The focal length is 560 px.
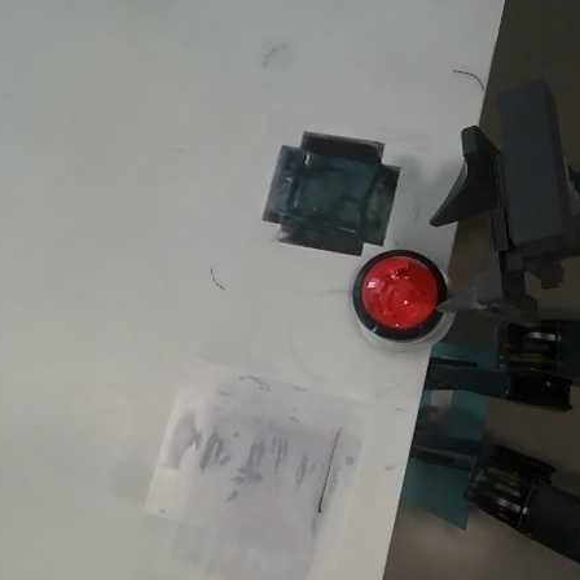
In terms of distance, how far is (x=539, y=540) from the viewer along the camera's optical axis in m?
0.746

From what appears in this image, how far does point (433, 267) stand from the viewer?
0.607 m

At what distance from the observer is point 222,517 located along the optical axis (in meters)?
0.616

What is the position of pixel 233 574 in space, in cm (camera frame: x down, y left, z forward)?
(30.5, 6.0, 59.9)

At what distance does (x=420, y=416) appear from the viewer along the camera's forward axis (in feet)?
4.184

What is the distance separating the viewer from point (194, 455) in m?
0.639

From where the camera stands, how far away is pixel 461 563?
3.995 feet

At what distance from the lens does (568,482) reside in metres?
1.221

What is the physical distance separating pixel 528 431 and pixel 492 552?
0.905 feet

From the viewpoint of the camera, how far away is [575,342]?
0.782 m

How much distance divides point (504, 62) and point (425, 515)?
3.879 feet

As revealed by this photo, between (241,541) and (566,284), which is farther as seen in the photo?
(566,284)

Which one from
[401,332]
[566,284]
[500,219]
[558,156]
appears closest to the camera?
[558,156]

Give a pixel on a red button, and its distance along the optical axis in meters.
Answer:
(386, 297), 0.585 meters

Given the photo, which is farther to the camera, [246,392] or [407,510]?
[407,510]

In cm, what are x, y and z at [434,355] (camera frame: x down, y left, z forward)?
(15.3, -33.8, 130.5)

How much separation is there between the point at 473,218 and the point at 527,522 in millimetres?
841

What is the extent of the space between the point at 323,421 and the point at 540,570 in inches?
34.77
